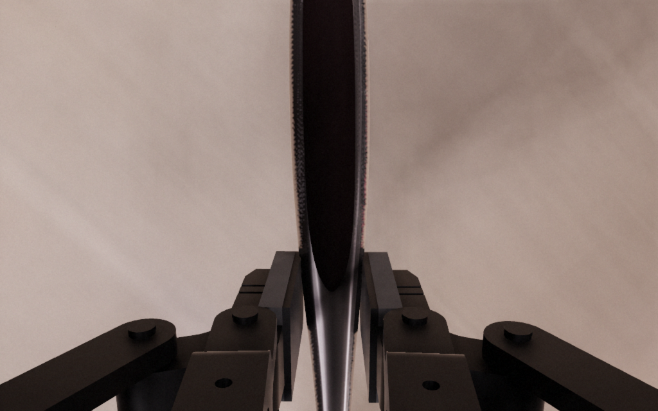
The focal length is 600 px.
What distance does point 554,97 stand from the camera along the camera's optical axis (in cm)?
21.7

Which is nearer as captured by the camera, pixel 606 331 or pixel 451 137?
pixel 451 137

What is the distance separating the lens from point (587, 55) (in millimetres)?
212

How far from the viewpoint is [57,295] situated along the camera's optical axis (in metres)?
0.241

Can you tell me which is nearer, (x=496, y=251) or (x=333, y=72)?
(x=333, y=72)

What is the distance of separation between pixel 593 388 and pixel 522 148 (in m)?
0.143

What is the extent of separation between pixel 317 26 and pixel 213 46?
93 millimetres

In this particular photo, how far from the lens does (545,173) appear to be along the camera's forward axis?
224 millimetres

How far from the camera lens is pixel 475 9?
8.22 inches

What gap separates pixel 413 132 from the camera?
0.725 ft

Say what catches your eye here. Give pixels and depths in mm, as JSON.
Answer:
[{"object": "silver utensil", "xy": [340, 103], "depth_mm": 134}]

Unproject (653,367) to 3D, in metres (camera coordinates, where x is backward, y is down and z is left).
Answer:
(-0.246, 0.067, -0.134)

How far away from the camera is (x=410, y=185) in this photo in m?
0.227

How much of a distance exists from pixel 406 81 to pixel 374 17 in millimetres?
25

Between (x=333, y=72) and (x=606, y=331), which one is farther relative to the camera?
(x=606, y=331)

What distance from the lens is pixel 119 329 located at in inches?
4.34

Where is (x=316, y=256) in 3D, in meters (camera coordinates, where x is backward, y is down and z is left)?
(-0.147, 0.013, 0.003)

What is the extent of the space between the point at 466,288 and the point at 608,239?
5.8cm
